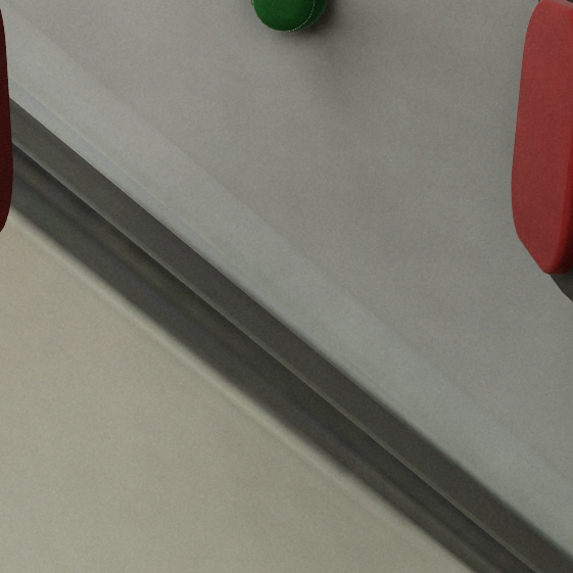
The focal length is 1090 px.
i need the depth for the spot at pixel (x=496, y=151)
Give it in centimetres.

22.4 cm.

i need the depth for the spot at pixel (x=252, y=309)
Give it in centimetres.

23.3 cm.

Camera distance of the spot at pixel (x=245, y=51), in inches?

8.7 in.

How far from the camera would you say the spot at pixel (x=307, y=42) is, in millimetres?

219 mm.

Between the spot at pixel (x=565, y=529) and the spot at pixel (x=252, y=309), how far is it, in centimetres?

9.1 cm.

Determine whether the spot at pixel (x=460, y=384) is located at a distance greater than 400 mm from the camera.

No.

